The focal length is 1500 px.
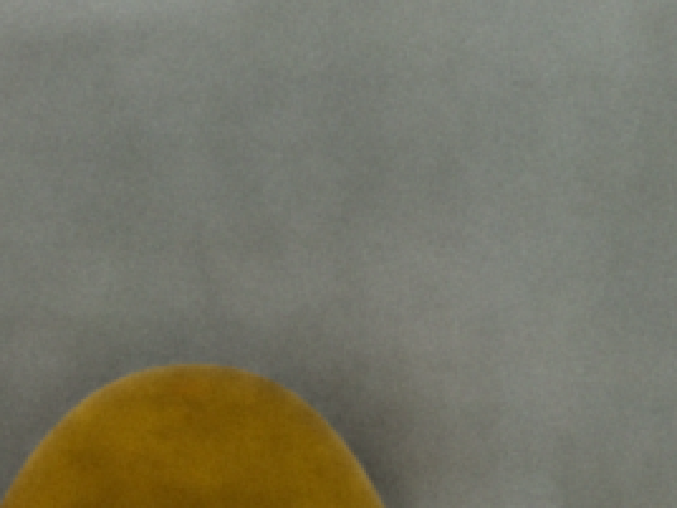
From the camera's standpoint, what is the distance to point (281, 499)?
10.9 cm

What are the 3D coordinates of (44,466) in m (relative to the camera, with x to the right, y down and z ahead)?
(-0.022, 0.016, 0.112)

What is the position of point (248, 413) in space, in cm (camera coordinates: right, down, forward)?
(-0.7, 1.2, 11.2)

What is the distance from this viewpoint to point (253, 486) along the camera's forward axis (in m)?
0.108

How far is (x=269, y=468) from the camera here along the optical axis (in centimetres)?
10.9

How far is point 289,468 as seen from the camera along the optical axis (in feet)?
0.361

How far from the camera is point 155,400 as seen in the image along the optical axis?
0.112 meters

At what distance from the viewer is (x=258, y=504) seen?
10.8cm

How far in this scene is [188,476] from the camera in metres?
0.107

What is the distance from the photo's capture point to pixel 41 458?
0.370ft

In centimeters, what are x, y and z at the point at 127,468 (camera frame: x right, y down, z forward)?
(-1.5, 1.5, 10.8)

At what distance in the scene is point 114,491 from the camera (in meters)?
0.107
